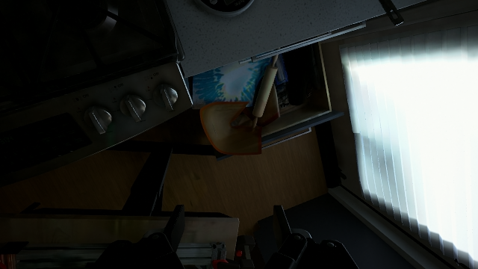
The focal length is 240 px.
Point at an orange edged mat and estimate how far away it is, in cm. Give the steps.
Pixel: (217, 113)
Edge pixels: (231, 101), (231, 154)
Apparent size = 154 - 101 = 53 px
Physical size: about 25.4 cm
Distance from the camera = focal length * physical size / apparent size = 240 * 25.4 / 53 = 115.0 cm
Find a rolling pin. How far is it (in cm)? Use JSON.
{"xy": [260, 105], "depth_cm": 120.9}
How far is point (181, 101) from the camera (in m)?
0.520
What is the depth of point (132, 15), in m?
0.490
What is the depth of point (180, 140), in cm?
145.4
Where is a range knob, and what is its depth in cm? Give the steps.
Pixel: (170, 96)
Edge pixels: (155, 88), (175, 103)
Apparent size = sqrt((175 - 155)^2 + (103 - 88)^2) = 25 px
Physical size: about 4.9 cm
Distance from the camera = focal length * physical size / apparent size = 240 * 4.9 / 25 = 47.0 cm
